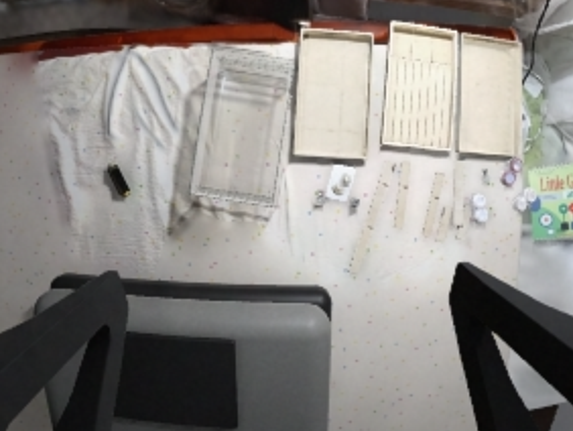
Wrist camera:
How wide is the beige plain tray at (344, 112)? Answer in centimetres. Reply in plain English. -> Just about 13.3 cm.
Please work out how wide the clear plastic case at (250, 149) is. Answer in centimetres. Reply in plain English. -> Best guess: 13.8 cm.
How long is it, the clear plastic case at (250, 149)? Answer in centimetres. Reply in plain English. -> Estimated 24.1 cm.
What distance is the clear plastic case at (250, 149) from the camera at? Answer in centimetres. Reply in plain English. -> Approximately 71.0 cm.
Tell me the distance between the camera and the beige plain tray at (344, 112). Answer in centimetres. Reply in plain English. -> Depth: 79.1 cm.
